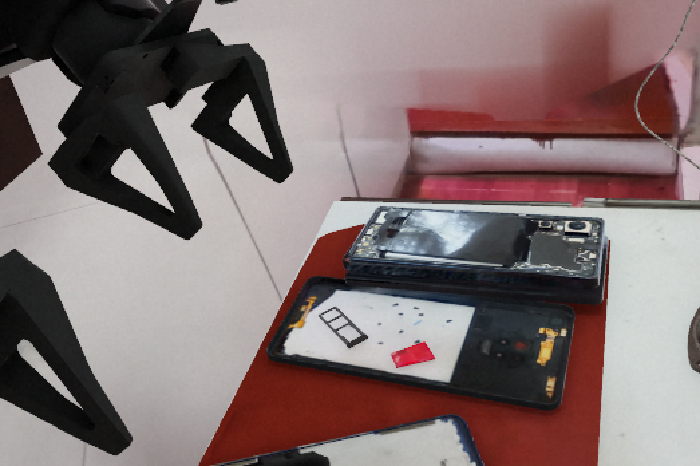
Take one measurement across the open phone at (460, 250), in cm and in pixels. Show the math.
True span: about 16.7 cm
Endpoints: (354, 242), (606, 262)
Apparent span = sqrt((606 - 354)^2 + (262 - 242)^2) = 253 px
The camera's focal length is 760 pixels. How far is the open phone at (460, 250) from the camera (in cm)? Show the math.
Distance = focal length * true span / apparent span = 760 * 16.7 / 253 = 50.2 cm
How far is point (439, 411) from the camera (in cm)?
43.2
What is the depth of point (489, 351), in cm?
45.8
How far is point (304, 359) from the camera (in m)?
0.488
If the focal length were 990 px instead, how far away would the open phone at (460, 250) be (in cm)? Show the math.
Distance = focal length * true span / apparent span = 990 * 16.7 / 253 = 65.3 cm
